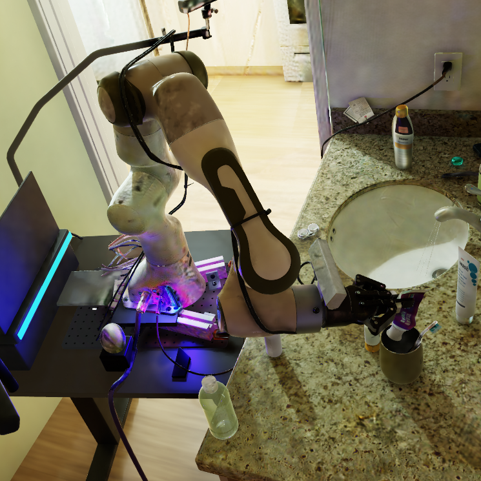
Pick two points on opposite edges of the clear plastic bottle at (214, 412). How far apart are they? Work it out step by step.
True size ≈ 5.7 cm
Edge pixels: (204, 416), (232, 406)
Size in pixels = √((232 - 204)² + (416 - 406)²) = 30 px
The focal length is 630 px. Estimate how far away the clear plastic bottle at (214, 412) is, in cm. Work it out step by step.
Depth = focal length · true size / size in pixels = 630 · 5.7 / 30 = 119.7 cm
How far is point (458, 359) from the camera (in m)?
1.294
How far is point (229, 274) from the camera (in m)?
1.118
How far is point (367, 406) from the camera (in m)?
1.252
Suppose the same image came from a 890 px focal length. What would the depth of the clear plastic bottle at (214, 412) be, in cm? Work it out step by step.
Depth = focal length · true size / size in pixels = 890 · 5.7 / 30 = 169.1 cm
